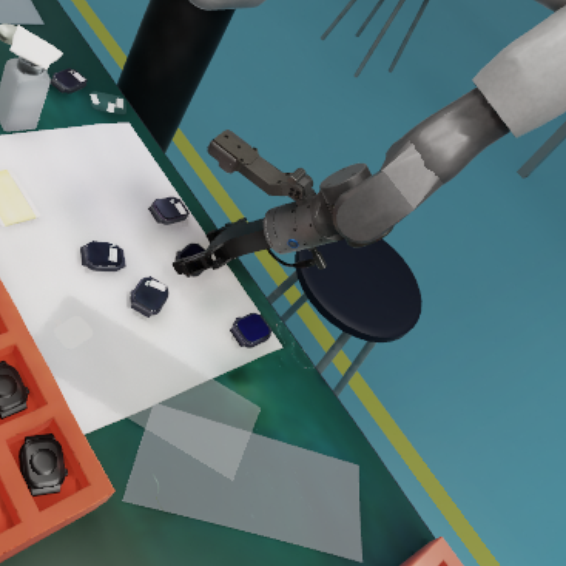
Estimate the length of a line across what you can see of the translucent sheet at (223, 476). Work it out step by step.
Actual span ≈ 26.7 cm
Edges: (137, 454), (359, 511)
Apparent span = sqrt((359 - 137)^2 + (511 - 454)^2) = 229 px
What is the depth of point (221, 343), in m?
0.92
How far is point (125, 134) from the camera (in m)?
1.10
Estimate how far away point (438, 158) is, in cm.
74.1
